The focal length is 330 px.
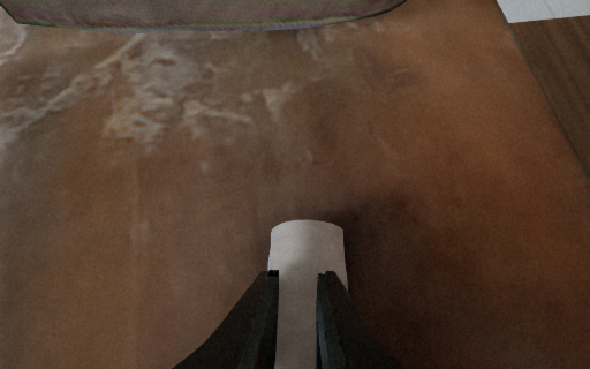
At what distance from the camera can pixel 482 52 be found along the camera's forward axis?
6.65 inches

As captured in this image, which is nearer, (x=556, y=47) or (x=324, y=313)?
(x=324, y=313)

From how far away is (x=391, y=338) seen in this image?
0.120 metres

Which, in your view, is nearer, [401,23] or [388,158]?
[388,158]

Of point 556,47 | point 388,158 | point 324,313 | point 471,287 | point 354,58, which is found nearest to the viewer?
point 324,313

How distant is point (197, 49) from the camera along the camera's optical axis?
0.169 metres

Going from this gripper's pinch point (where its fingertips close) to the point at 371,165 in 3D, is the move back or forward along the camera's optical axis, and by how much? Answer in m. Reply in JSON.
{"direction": "forward", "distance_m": 0.048}

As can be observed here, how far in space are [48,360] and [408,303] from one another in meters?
0.131

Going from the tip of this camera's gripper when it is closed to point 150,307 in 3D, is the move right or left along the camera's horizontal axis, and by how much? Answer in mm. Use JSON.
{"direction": "left", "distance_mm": 55}

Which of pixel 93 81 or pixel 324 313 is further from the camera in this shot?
pixel 93 81

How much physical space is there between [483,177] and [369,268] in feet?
0.214

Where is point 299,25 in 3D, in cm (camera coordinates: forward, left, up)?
(17.1, -0.2, 8.2)

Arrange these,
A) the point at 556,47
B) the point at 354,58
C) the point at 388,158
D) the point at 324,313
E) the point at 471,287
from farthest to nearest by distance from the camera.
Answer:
the point at 556,47 > the point at 354,58 > the point at 388,158 > the point at 471,287 > the point at 324,313

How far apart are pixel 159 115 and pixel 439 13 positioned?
0.511 feet

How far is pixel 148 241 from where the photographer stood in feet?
0.435

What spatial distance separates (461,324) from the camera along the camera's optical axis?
0.122 metres

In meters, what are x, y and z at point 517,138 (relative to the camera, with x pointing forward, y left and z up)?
(0.150, -0.101, 0.021)

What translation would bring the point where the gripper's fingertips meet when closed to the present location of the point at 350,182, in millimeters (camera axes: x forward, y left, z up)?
(45, -23, 31)

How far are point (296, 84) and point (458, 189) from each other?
0.288ft

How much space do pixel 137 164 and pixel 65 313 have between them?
0.063 metres

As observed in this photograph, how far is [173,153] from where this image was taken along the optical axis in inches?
5.79

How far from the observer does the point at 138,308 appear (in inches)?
4.85

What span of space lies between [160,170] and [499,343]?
0.488 ft

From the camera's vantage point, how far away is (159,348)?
0.118 m

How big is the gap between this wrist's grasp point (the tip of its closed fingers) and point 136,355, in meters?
0.068

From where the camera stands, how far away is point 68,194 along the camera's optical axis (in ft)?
0.459

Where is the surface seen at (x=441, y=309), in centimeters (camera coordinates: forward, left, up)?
(12.4, -5.5, -4.7)
